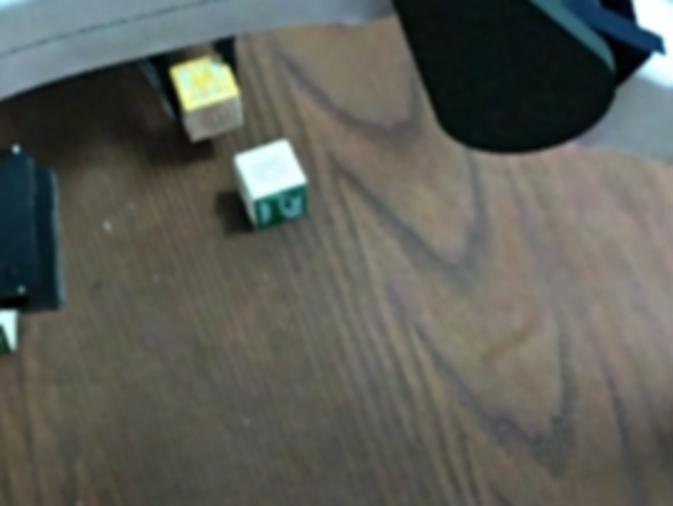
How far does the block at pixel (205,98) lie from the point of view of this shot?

Roughly 95.2cm.

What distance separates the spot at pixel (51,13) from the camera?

Roughly 60.4cm.

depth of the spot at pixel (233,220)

Roughly 96.9cm.

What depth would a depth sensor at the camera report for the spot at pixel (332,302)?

Roughly 93.7cm.

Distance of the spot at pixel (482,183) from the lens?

Roughly 97.5cm.

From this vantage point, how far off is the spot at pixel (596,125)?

Roughly 65.7cm.

